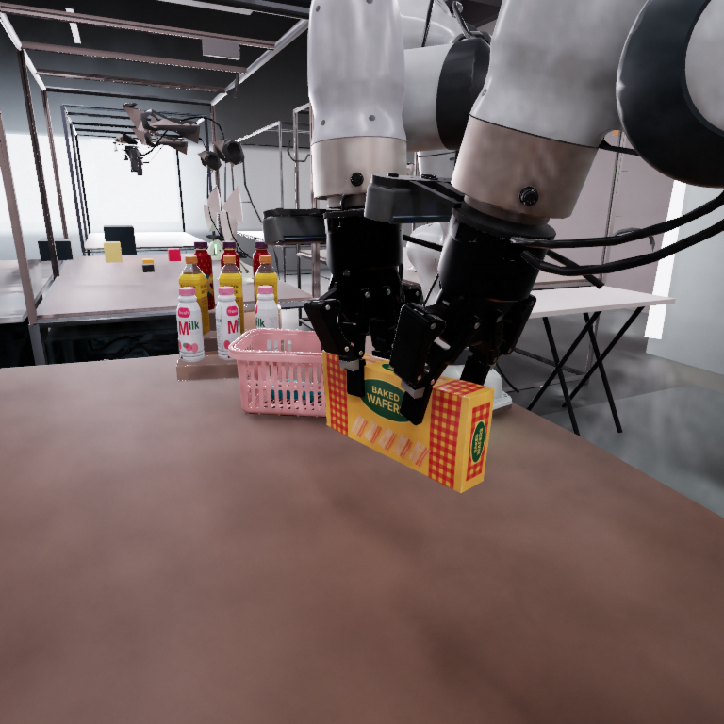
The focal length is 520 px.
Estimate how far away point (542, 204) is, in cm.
33.1
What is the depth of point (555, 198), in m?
0.331
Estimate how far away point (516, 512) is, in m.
0.789
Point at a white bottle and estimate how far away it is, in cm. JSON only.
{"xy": [193, 325], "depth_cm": 132.0}
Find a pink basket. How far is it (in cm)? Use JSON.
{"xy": [306, 354], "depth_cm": 105.2}
